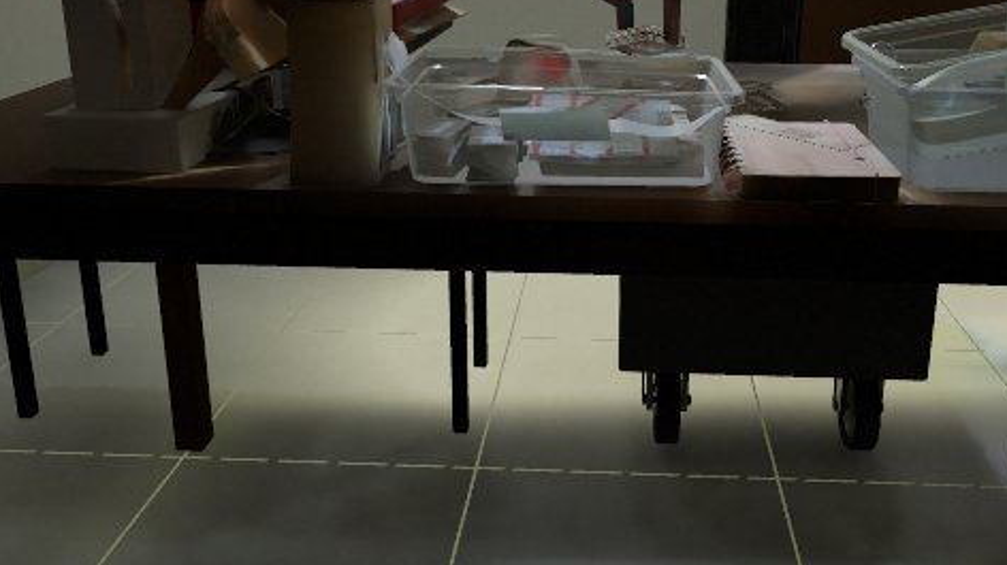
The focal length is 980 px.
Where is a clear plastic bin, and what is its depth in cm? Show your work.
Pixel: (619, 101)
Edge pixels: (403, 113), (725, 119)
Size in pixels = √((725 - 403)² + (119 - 113)²) = 322 px
Real size ≈ 32.1 cm
Distance = focal length × real size / size in pixels = 980 × 32.1 / 322 = 97.7 cm
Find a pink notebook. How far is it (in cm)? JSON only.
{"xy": [869, 175], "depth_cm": 94.8}
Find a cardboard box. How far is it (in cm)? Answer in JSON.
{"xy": [323, 103], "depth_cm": 97.2}
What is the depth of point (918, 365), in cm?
174.1
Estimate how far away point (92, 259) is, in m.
1.057
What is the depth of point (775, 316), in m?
1.729
